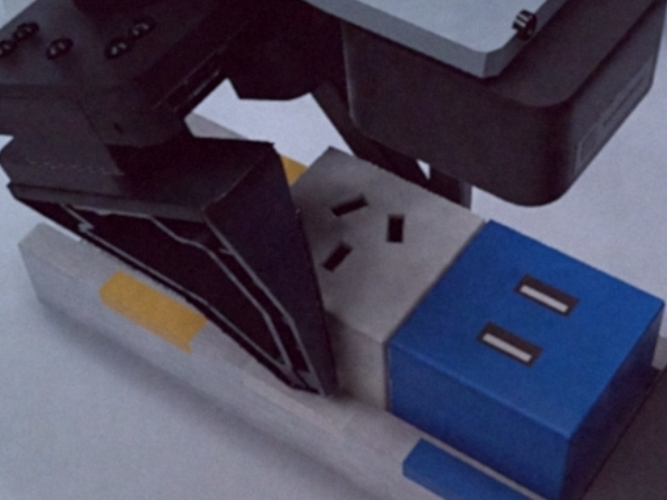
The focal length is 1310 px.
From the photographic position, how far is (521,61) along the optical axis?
201 mm

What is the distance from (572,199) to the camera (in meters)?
0.38

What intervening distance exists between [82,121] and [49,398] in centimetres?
13.0

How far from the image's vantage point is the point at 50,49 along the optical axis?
0.24 metres

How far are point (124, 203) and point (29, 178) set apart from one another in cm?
3.0

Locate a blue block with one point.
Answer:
[487,348]

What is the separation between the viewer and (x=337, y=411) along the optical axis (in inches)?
12.10

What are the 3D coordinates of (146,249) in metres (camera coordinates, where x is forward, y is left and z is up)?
(0.286, 0.041, 0.000)

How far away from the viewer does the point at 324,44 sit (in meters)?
0.25

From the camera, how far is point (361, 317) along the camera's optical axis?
291mm

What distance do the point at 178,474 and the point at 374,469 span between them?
5.3cm

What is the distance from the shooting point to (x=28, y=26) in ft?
0.86

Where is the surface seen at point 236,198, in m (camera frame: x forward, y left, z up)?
(0.238, 0.018, 0.009)

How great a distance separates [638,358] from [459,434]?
4.3 cm

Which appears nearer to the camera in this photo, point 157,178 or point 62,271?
point 157,178

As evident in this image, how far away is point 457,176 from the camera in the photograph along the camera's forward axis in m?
0.21
